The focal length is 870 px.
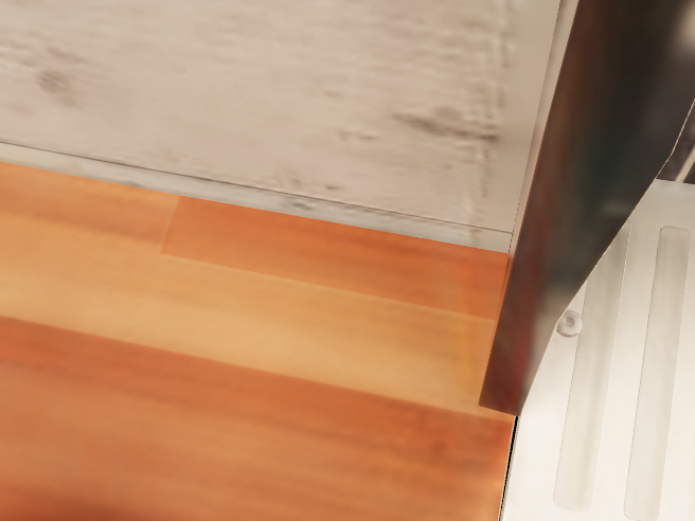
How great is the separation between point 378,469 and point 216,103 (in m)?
0.103

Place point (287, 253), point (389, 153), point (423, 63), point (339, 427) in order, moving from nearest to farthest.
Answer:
point (423, 63) → point (389, 153) → point (339, 427) → point (287, 253)

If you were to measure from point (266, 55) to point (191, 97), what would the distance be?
3.2 centimetres

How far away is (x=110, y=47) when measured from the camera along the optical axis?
7.93 inches

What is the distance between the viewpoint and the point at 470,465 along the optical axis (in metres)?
0.230

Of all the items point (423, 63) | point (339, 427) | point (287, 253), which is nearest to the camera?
point (423, 63)

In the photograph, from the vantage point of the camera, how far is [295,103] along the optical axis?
0.204 meters

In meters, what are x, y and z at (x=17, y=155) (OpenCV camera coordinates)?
(-0.099, -0.032, 0.272)

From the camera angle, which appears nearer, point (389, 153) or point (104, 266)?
point (389, 153)

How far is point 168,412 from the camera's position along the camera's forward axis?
0.799 feet

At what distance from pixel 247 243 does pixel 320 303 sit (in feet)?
0.097

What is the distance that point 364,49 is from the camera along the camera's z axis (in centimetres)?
17.8

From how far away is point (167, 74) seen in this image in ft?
0.677

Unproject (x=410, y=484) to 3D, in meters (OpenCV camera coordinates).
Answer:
(0.017, 0.060, 0.230)

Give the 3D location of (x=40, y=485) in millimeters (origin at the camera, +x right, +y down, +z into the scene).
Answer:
(-82, 60, 239)

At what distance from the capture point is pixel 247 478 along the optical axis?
234 mm

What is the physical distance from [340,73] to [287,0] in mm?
23

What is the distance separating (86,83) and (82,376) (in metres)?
0.082

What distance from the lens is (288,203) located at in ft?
0.843

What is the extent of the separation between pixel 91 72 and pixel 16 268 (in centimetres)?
7.8

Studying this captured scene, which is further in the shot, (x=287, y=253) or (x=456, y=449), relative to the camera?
(x=287, y=253)

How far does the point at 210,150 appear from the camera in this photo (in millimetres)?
237
